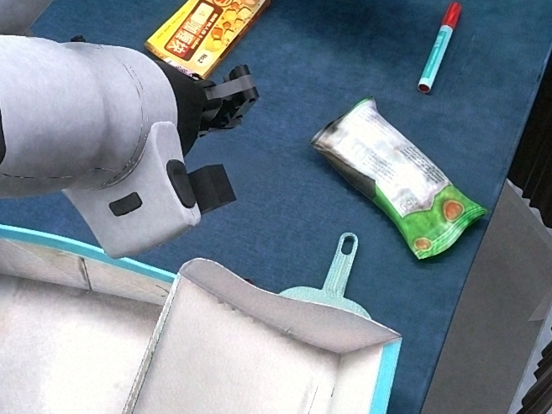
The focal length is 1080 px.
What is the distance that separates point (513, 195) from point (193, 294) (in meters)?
1.045

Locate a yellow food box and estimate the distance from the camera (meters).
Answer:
(221,7), 1.296 meters

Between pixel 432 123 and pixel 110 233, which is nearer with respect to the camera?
pixel 110 233

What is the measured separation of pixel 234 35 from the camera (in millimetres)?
1277

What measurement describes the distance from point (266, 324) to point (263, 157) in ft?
0.754

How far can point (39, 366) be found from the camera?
1061 mm

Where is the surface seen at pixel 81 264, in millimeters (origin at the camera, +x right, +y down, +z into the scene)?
(-190, 57, 1056)

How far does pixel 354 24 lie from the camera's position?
132.0 cm

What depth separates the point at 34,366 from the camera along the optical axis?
3.478ft

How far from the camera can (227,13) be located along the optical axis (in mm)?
1293

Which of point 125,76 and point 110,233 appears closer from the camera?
point 125,76

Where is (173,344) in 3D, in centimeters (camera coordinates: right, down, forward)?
(-9.4, 12.6, 99.1)

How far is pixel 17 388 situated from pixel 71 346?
66 millimetres

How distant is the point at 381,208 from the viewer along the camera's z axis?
1172 mm

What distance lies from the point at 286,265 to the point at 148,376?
0.766 ft

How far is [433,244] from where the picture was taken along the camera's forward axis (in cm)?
114.8

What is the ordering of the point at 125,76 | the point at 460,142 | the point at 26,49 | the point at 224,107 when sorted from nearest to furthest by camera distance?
the point at 26,49 → the point at 125,76 → the point at 224,107 → the point at 460,142

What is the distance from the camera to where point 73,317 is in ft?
3.570
